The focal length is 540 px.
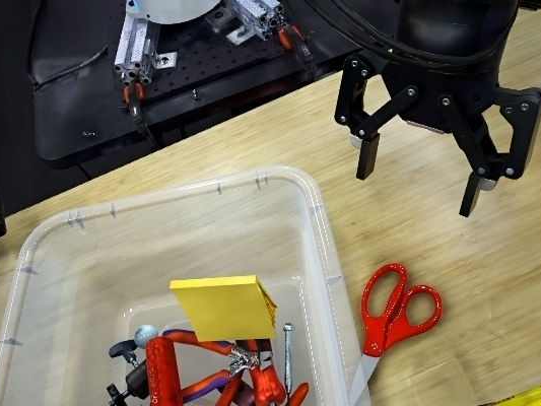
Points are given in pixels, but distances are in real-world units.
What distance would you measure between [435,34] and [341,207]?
0.908ft

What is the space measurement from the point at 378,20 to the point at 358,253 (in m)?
0.43

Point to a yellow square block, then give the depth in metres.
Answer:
[233,318], 0.484 metres

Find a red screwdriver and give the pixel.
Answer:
[162,361]

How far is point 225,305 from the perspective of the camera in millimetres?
473

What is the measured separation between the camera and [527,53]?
2.176ft

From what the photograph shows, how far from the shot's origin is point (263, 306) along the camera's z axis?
1.538 feet

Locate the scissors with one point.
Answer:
(374,337)

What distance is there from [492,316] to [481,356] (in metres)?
0.04

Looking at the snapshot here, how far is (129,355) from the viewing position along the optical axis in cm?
53.2

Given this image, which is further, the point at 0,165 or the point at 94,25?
the point at 0,165

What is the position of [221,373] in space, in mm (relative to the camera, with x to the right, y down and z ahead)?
(-44, 152, 487)

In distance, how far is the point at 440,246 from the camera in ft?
1.79

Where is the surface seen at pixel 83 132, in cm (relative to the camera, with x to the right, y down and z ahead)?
(-28.6, -10.8, 83.0)

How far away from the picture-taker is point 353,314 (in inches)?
20.75

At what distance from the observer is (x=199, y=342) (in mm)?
515

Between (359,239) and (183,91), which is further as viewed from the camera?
(183,91)

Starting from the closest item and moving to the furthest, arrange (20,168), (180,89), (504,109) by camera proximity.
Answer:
(504,109) → (180,89) → (20,168)

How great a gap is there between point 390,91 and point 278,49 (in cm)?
44.7

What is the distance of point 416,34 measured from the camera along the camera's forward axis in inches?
14.00
